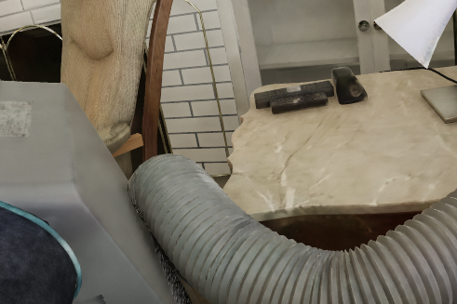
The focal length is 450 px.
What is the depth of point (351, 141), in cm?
80.9
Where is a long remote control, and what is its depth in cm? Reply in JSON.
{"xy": [345, 82], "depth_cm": 99.3}
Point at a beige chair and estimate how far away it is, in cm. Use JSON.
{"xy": [100, 42], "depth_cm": 113.0}
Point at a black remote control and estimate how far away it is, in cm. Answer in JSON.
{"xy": [259, 98], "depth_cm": 104.1}
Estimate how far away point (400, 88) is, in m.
0.963
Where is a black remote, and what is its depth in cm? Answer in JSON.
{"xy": [288, 102], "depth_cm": 99.0}
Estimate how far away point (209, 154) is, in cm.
189.9
